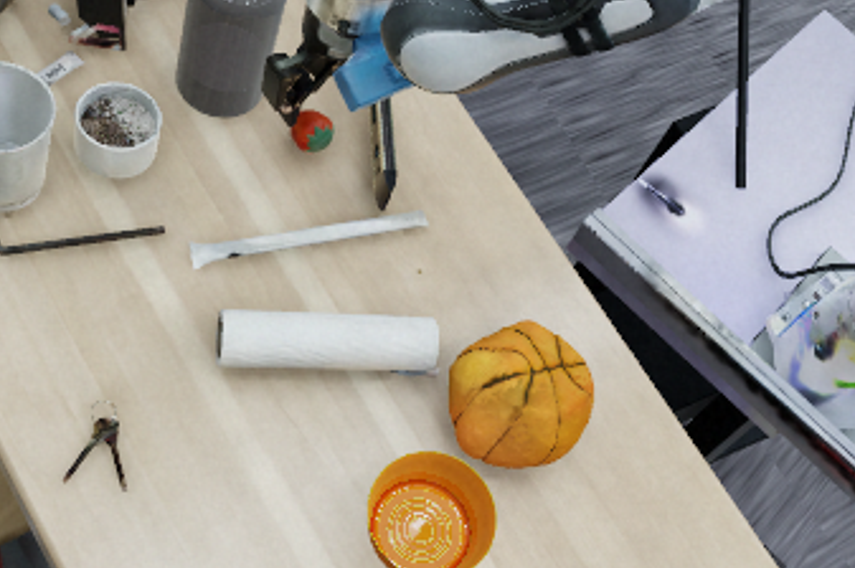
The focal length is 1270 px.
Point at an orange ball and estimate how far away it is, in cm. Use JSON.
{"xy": [534, 381], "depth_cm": 116.6}
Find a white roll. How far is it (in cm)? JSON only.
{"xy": [402, 343], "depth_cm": 120.6}
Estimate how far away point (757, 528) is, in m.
2.40
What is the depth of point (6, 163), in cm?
111.8
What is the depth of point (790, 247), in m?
1.59
